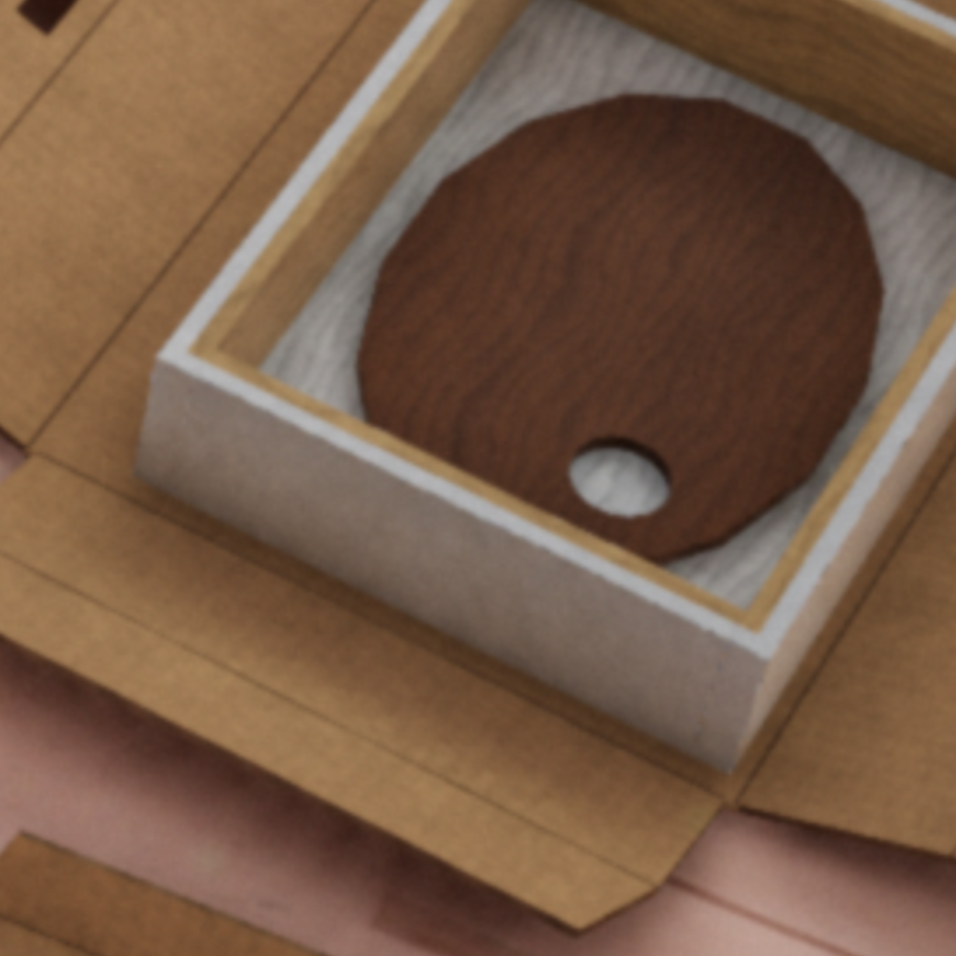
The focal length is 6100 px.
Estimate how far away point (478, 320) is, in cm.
143.9
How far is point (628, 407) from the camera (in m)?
1.427
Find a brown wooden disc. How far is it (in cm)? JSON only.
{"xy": [600, 236], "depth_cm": 146.2}
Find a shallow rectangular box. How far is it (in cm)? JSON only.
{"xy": [243, 383], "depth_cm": 137.2}
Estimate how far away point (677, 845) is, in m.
1.345
